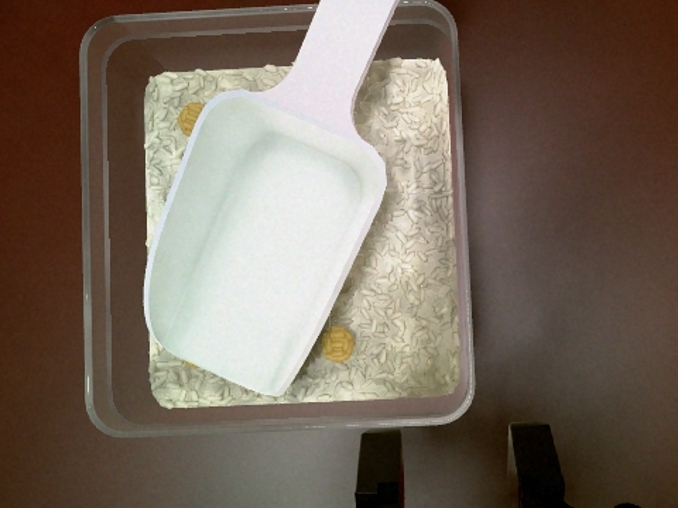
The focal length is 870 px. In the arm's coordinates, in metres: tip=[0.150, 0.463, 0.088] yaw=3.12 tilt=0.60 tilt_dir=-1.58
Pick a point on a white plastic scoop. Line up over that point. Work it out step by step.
White plastic scoop: pixel (225, 268)
Going straight down, the gripper lands at: (449, 388)
Error right in the picture ≈ -0.064 m
Error up in the picture ≈ 0.045 m
Picture right, in the arm's axes = (cos(yaw), sin(yaw)) = (cos(3.12), sin(3.12)) = (-1.000, 0.022)
Picture up, in the arm's axes = (-sin(yaw), cos(yaw)) = (-0.022, -1.000)
Move = error right × picture right + error up × picture up = -0.064 × (-1.000, 0.022) + 0.045 × (-0.022, -1.000) = (0.063, -0.046) m
Target = tip + move = (0.150, 0.463) + (0.063, -0.046) = (0.213, 0.417) m
Length of the move = √(0.063² + (-0.046)²) = 0.078 m
Lined up already (within 0.02 m)? 0.078 ≥ 0.02, so no
